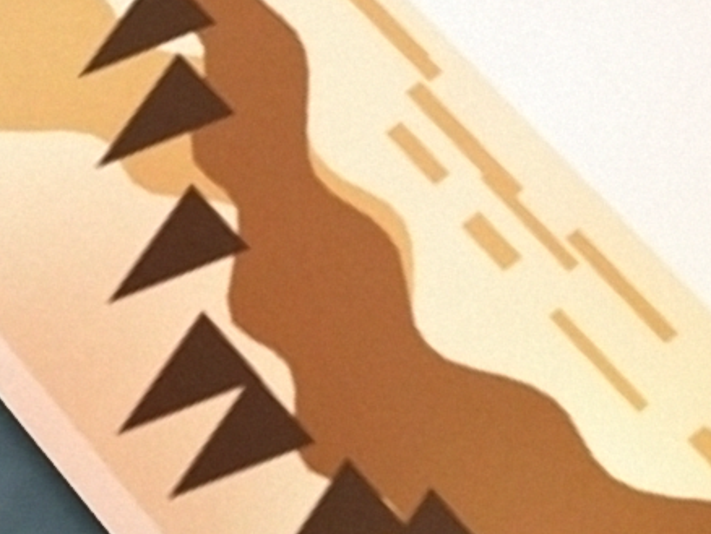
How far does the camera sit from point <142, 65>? Seen from the camera, point <142, 65> lies at a depth of 50.0 centimetres.
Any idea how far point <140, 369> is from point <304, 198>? The direct distance between point <140, 369> and point <304, 198> works out to 2.2 centimetres.
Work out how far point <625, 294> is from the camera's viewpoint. From the viewpoint of this photo, point <625, 294> is 48.9 centimetres away.
